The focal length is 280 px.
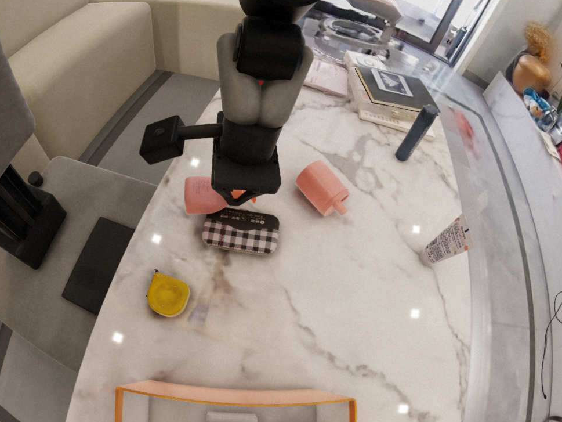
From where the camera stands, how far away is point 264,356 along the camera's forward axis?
12.05 inches

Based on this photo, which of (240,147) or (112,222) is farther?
(112,222)

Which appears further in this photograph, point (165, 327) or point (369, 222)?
point (369, 222)

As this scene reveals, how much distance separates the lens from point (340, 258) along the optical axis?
15.49 inches

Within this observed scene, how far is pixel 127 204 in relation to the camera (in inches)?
22.22

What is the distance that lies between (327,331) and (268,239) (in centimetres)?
14.4

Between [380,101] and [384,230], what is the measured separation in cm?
29.0

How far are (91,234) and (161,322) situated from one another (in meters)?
0.342

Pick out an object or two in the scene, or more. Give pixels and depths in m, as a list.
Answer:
- cream book (388, 123): 0.568 m
- salmon pink cylinder (329, 196): 0.387 m
- black notebook (413, 87): 0.599 m
- white lotion tube (446, 248): 0.367 m

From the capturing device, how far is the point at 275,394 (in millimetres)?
247

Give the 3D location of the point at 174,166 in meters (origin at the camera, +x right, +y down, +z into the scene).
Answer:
(-0.169, -0.071, 0.419)

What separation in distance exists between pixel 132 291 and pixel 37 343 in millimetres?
354

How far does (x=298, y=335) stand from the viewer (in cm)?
32.7

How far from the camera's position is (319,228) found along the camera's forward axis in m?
0.412

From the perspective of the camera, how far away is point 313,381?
0.299 m

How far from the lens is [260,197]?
42.0 cm

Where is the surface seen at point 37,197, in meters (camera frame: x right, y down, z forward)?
(-0.498, -0.030, 0.418)

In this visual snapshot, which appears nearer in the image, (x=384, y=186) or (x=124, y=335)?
(x=124, y=335)
